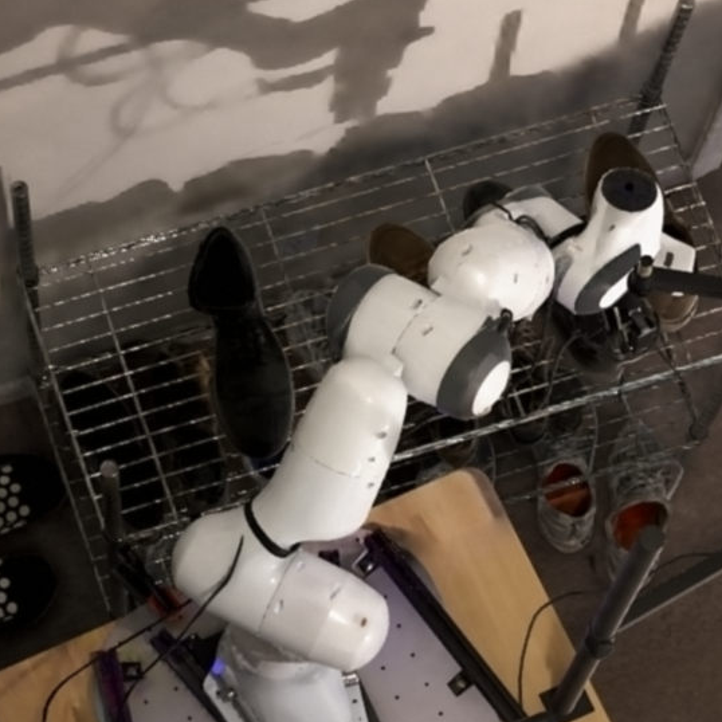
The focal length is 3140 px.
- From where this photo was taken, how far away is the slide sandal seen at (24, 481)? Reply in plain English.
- From the look of it, the slide sandal seen at (24, 481) is 4.63 m from the camera.
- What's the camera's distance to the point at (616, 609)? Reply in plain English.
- From where the picture was taken, the point at (616, 609) is about 3.39 m away.
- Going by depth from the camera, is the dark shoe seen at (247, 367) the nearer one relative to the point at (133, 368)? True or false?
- true
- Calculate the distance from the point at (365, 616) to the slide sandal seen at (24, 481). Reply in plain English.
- Measured point to point, the point at (365, 616) and the slide sandal seen at (24, 481) are 1.27 m apart.
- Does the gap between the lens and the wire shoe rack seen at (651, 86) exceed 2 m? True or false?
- true
